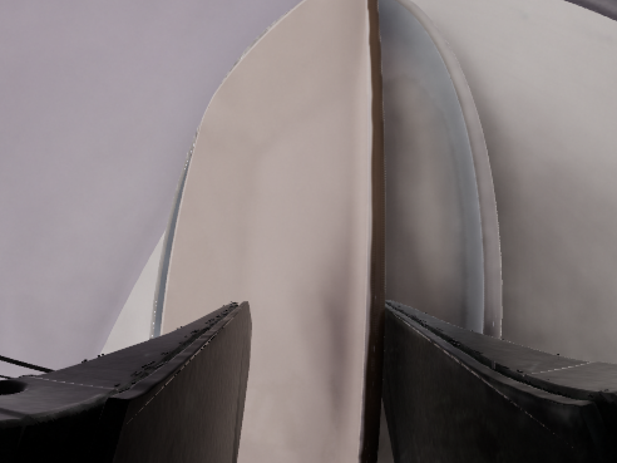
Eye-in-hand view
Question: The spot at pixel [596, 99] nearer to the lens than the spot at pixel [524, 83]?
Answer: Yes.

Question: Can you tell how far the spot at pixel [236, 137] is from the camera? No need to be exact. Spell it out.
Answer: Twenty-two centimetres.

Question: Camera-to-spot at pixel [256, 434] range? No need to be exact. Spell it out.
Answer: Fifteen centimetres.

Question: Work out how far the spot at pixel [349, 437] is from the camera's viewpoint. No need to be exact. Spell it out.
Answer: Ten centimetres.

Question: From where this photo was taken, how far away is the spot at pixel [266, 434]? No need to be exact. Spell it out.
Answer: Fourteen centimetres.

